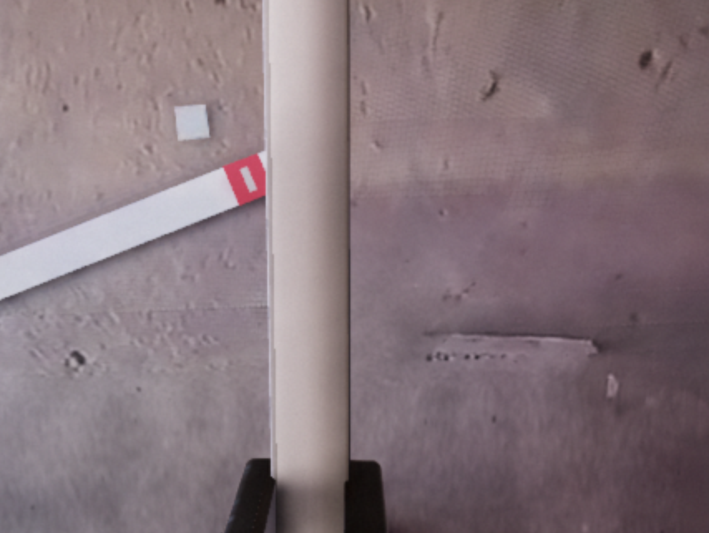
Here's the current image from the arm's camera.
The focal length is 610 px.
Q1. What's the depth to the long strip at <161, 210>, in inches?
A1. 36.3 inches

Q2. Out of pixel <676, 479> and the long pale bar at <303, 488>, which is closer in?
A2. the long pale bar at <303, 488>

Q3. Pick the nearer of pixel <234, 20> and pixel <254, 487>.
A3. pixel <254, 487>

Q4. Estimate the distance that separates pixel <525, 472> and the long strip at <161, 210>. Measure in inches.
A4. 29.1 inches

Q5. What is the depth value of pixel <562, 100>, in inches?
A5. 37.3 inches

